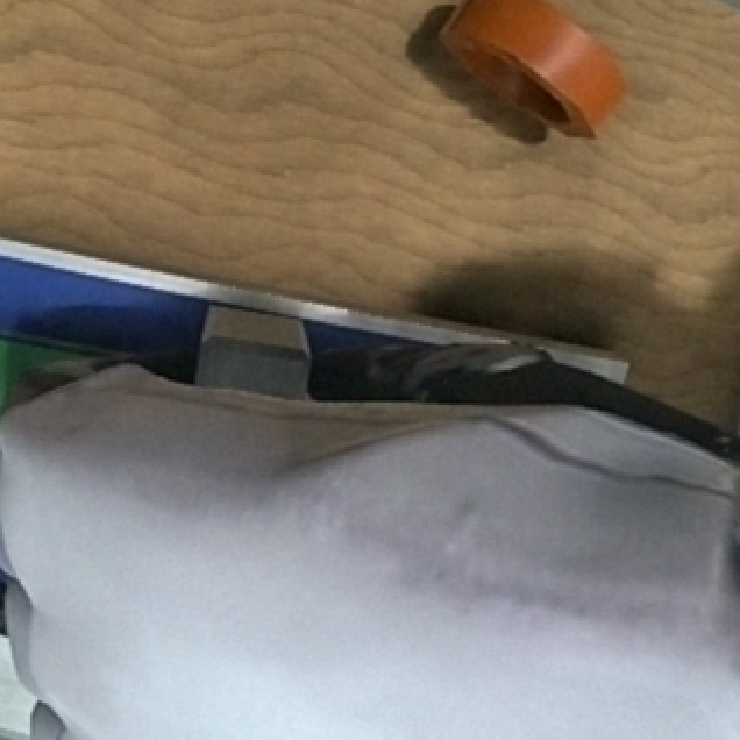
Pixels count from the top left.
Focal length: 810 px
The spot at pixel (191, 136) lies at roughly 0.187 m from the camera.
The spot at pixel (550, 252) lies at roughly 0.209 m from the camera.
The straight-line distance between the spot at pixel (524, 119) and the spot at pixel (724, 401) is 0.106 m.
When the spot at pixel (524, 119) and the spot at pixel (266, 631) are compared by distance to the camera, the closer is the spot at pixel (266, 631).
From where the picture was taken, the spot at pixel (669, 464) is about 0.070 m away.
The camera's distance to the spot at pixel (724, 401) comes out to 0.232 m.
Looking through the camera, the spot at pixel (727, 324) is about 0.225 m away.
